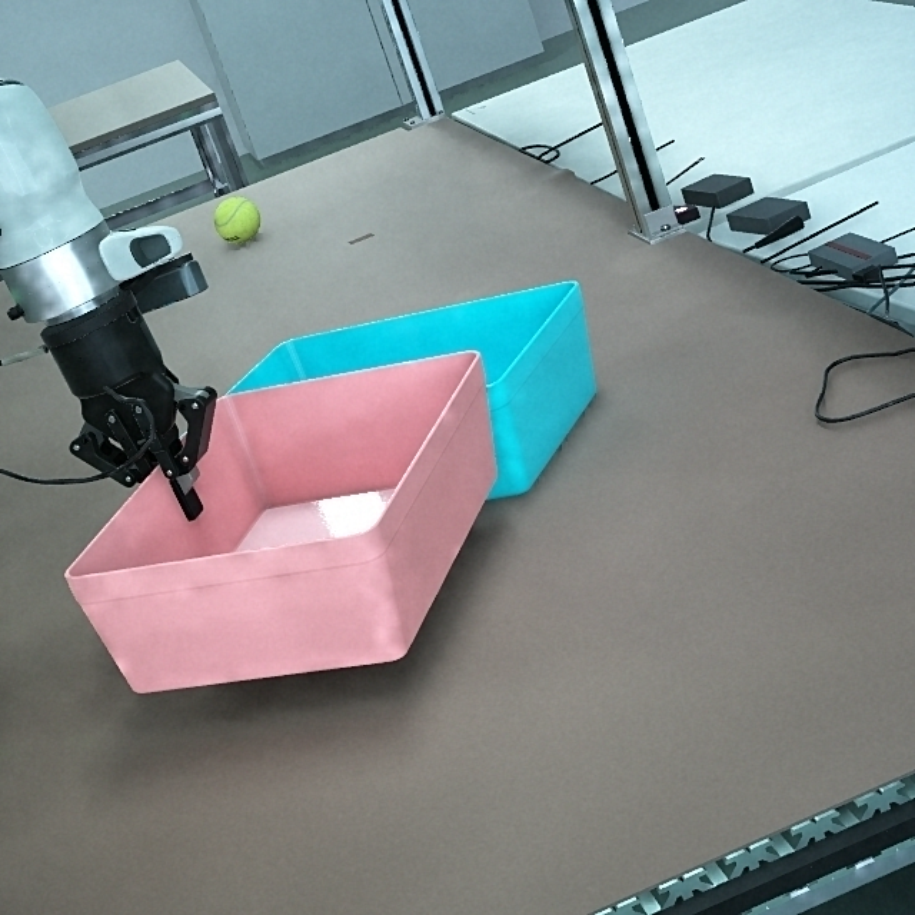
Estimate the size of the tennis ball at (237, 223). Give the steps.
True size ≈ 6.6 cm
Opposite edges: (237, 197), (237, 242)
Size in the image = 242 - 197 = 45 px
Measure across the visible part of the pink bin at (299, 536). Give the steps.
True size ≈ 33.1 cm
Opposite edges: (66, 572), (487, 495)
Size in the image = √((487 - 66)² + (572 - 495)²) = 428 px
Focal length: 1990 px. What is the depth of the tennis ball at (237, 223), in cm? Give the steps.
Distance from the camera = focal length · true size / size in the image = 1990 · 6.6 / 45 = 291.9 cm
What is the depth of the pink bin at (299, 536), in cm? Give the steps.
Distance from the camera = focal length · true size / size in the image = 1990 · 33.1 / 428 = 153.9 cm
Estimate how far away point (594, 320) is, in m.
2.03
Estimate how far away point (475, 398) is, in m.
1.55
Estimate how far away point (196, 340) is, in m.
2.50
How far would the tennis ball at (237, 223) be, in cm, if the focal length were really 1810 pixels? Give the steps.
Distance from the camera = focal length · true size / size in the image = 1810 · 6.6 / 45 = 265.5 cm
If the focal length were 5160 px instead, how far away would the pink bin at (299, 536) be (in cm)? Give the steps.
Distance from the camera = focal length · true size / size in the image = 5160 · 33.1 / 428 = 399.1 cm
